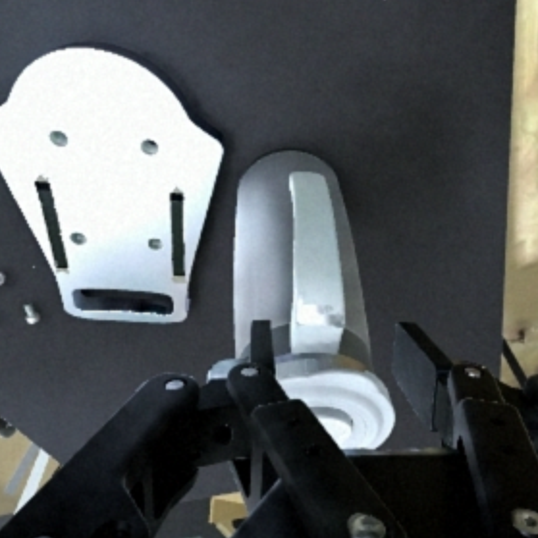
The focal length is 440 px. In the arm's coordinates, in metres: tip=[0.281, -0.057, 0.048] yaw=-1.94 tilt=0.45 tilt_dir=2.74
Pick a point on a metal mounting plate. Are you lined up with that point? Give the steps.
Metal mounting plate: at (83, 191)
Where the gripper would land: (310, 219)
Offset right in the image ≈ -0.177 m
Offset up in the image ≈ -0.073 m, ignoring height (the point only appears above the landing spot because of the viewpoint)
Image right, in the arm's axes = (cos(yaw), sin(yaw)) = (cos(-1.94), sin(-1.94)) = (-0.361, -0.933)
Image up, in the arm's axes = (-sin(yaw), cos(yaw)) = (0.933, -0.361)
Move = offset right * image right + offset up * image up = -0.177 * (-0.361, -0.933) + (-0.073) * (0.933, -0.361) = (-0.004, 0.191) m
New position = tip + move = (0.281, -0.057) + (-0.004, 0.191) = (0.277, 0.134) m
Length of the move = sqrt((-0.004)^2 + 0.191^2) = 0.191 m
Lined up (within 0.02 m)? 0.191 >= 0.02, so no
